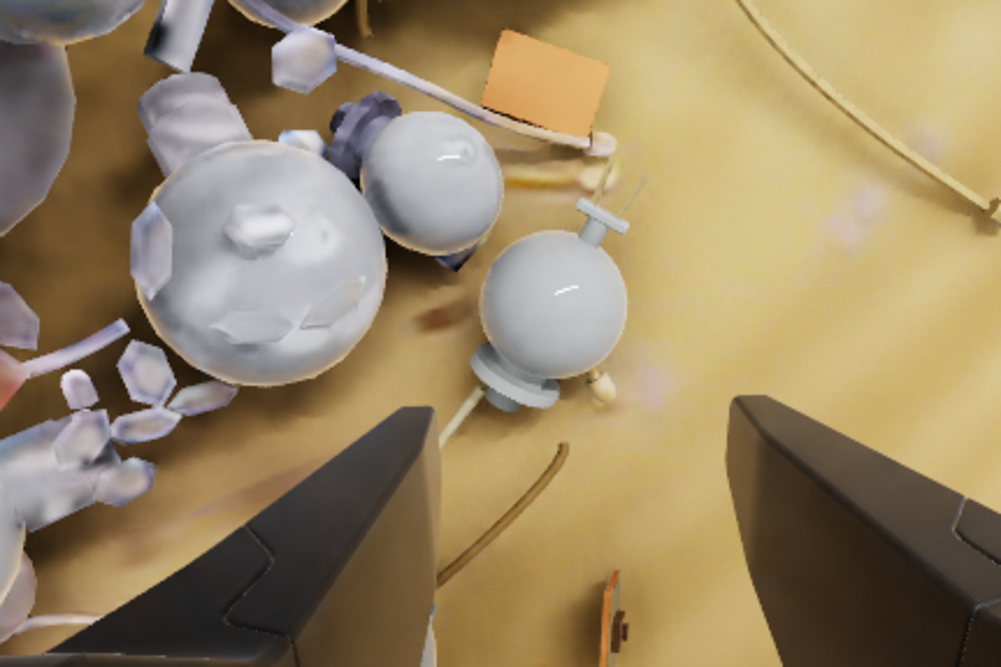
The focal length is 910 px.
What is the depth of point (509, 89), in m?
0.152
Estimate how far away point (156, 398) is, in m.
0.123
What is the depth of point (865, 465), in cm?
8.5
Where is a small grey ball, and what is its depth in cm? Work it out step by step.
Pixel: (549, 298)
Endpoints: (480, 290), (622, 331)
Size in pixels = √((622 − 480)² + (331 − 290)²) = 148 px
Physical size ≈ 2.3 cm
Depth = focal length × physical size ÷ size in pixels = 910 × 2.3 ÷ 148 = 14.1 cm
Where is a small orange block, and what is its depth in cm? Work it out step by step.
Pixel: (533, 82)
Endpoints: (490, 67), (598, 103)
Size in pixels = √((598 − 490)² + (103 − 67)²) = 114 px
Physical size ≈ 1.9 cm
Depth = focal length × physical size ÷ size in pixels = 910 × 1.9 ÷ 114 = 15.2 cm
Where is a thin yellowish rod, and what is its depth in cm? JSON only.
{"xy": [995, 210], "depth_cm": 15.9}
